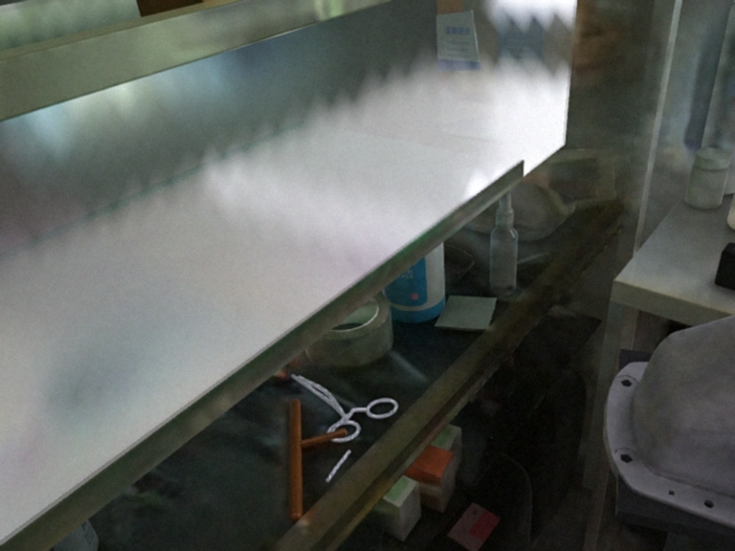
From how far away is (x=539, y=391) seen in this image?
0.903 meters

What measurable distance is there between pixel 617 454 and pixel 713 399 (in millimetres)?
84

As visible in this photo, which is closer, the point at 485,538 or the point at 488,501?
the point at 485,538

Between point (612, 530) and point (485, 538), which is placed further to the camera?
point (612, 530)

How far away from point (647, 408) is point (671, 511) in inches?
2.68

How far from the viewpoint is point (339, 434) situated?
1.864 feet

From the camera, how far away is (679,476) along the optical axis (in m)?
0.411

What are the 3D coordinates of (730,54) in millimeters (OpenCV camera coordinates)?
(415, -253, 684)

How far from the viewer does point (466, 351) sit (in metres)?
0.661

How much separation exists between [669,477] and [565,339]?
0.597 metres

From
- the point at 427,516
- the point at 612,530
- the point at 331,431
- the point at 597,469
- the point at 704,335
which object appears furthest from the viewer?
the point at 612,530

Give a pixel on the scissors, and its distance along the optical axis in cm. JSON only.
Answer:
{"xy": [304, 382], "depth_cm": 64.8}

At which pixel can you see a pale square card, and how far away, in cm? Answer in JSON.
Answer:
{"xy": [456, 319], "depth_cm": 71.5}

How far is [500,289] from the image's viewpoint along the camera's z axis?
2.451ft

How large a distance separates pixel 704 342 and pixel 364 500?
0.992 feet

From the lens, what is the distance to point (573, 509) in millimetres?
1179

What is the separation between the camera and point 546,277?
30.08 inches

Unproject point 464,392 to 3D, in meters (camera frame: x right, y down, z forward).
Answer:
(0.102, 0.123, 0.628)

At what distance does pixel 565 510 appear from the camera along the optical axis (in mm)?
1179
